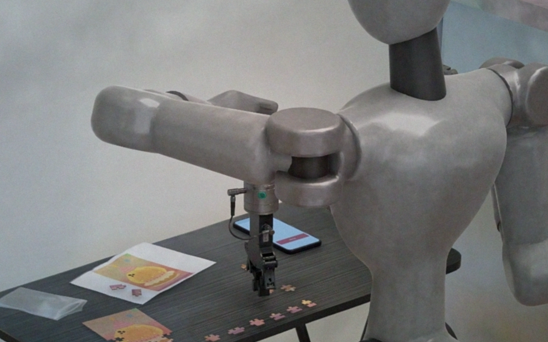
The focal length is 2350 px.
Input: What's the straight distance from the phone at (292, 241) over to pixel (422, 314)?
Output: 0.6 metres.
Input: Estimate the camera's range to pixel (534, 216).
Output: 3.7 metres.
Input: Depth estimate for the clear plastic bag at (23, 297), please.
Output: 3.8 metres.
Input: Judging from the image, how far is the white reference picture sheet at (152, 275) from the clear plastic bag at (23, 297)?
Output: 0.2 metres.
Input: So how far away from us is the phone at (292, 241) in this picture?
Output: 4.1 metres.
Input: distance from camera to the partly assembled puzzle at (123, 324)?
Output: 3.8 metres.
